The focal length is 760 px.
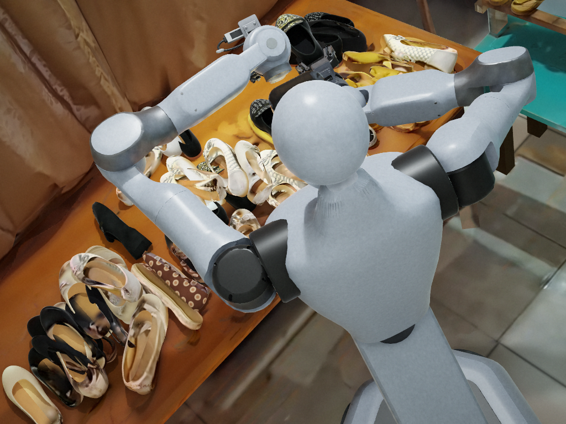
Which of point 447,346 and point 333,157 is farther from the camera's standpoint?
point 447,346

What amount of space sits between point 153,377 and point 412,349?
0.60 metres

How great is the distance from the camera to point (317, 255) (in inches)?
47.26

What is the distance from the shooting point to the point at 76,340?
5.953ft

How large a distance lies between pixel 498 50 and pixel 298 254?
66.3cm

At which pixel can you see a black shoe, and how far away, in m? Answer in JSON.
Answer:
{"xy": [130, 237], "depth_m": 1.958}

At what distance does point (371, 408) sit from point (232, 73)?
1.06m

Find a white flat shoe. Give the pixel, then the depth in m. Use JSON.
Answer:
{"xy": [173, 162], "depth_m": 2.045}

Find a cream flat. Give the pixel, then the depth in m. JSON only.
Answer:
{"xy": [247, 159], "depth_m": 2.031}

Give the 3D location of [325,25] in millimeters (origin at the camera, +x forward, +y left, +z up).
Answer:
(2251, -126, 558)

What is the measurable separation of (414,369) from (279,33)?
0.73 metres

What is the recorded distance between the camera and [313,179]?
1076mm

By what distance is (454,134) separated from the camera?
127.5cm

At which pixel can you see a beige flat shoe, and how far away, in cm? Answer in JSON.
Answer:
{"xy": [41, 405], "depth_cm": 179.2}

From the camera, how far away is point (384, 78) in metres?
1.65

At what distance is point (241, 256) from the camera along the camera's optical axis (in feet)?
4.11

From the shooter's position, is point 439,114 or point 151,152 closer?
point 439,114

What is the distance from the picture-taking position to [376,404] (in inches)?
80.54

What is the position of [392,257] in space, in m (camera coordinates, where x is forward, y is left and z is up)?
(1.243, -0.181, -0.075)

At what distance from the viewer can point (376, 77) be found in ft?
6.75
